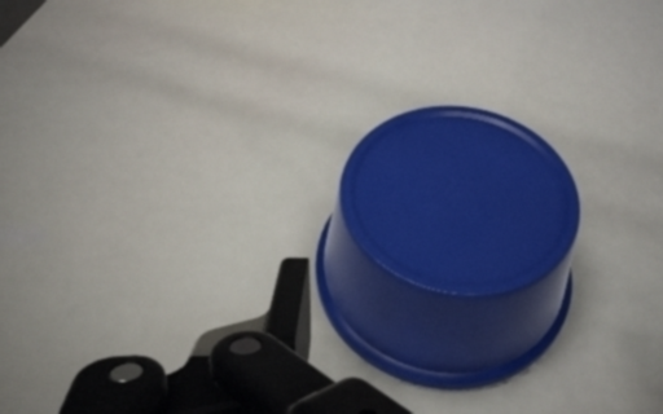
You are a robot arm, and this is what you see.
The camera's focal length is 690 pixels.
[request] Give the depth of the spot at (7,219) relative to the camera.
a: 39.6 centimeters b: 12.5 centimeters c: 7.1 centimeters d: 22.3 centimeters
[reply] d
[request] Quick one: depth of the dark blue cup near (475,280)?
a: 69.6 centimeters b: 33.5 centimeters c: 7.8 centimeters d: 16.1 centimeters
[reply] d
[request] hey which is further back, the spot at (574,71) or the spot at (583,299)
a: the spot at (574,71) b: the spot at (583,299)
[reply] a
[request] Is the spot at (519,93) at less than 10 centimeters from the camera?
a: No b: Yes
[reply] a
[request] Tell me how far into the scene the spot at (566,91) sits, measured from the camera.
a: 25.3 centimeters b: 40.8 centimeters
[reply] a
